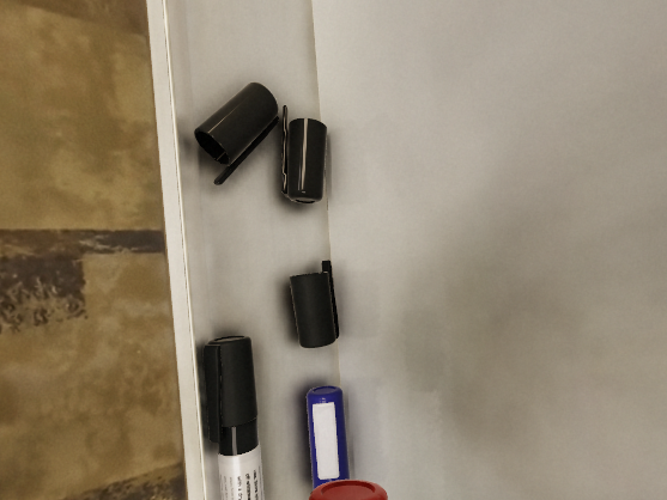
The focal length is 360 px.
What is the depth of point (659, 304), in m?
0.065
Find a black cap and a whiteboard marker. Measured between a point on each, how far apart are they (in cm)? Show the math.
Black cap: pixel (236, 384), depth ~ 13.0 cm
Whiteboard marker: pixel (249, 479), depth ~ 13.3 cm
Offset in the image plane ~ 3.5 cm
Depth offset = 13.3 - 13.0 = 0.3 cm
Distance = sqrt(offset in the image plane**2 + depth offset**2) = sqrt(3.5**2 + 0.3**2) = 3.5 cm
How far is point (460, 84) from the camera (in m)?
0.098
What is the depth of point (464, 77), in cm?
9.7
